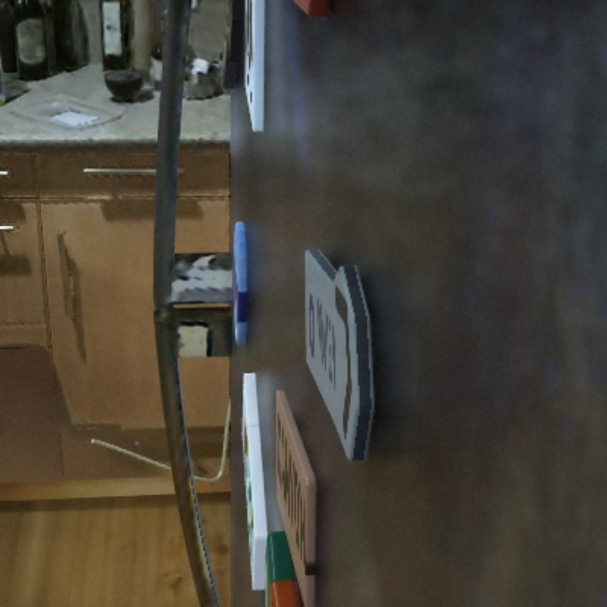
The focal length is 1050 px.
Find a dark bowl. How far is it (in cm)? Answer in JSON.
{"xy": [117, 82], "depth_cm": 224.4}
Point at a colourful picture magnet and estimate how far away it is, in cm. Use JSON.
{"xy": [255, 534], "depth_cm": 47.1}
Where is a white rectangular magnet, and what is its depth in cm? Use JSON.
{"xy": [254, 82], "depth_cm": 43.6}
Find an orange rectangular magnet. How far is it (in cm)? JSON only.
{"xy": [296, 493], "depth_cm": 32.3}
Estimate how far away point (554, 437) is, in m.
0.116
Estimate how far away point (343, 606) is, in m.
0.263
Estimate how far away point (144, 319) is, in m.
2.236
